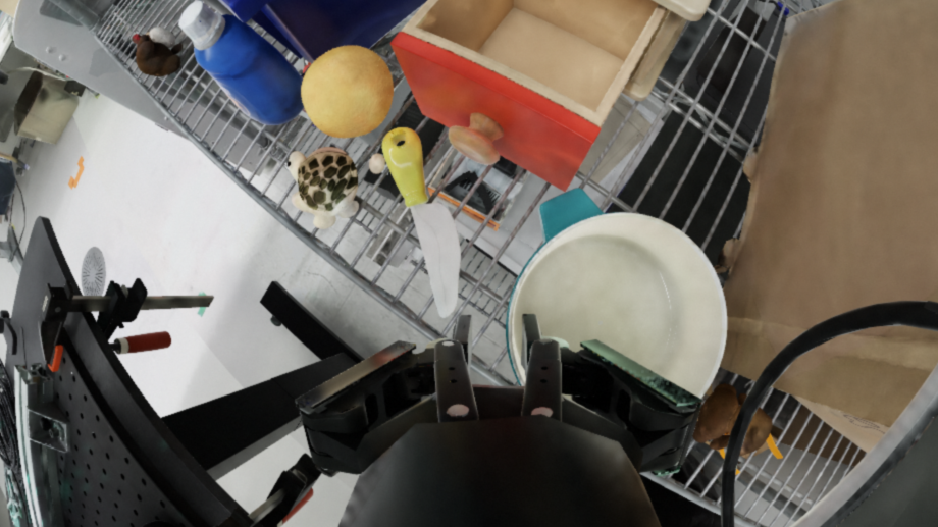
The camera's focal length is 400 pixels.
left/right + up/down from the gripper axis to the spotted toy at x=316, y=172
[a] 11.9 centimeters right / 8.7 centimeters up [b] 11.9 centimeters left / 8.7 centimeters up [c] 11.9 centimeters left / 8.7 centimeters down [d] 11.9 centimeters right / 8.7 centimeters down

[b] 11.9 centimeters left / 8.7 centimeters up

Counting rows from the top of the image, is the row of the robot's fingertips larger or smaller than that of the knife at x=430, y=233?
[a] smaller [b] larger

[b] larger

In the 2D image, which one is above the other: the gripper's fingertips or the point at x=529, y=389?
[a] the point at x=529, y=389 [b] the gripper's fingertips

[b] the gripper's fingertips

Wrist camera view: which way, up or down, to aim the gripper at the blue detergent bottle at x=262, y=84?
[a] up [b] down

[a] up

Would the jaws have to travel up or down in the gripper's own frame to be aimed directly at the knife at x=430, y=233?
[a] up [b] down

[a] up

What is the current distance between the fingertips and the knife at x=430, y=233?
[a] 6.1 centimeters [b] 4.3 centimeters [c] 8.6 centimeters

[c] 8.6 centimeters

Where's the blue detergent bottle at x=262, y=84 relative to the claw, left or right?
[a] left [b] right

[a] left

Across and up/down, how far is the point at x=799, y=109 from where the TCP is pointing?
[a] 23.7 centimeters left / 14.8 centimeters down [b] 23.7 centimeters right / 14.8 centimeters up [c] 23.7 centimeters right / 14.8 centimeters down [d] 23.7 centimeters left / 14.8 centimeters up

[b] 23.7 centimeters right / 14.8 centimeters up

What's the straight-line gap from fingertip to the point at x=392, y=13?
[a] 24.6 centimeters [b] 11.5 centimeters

[a] 24.6 centimeters

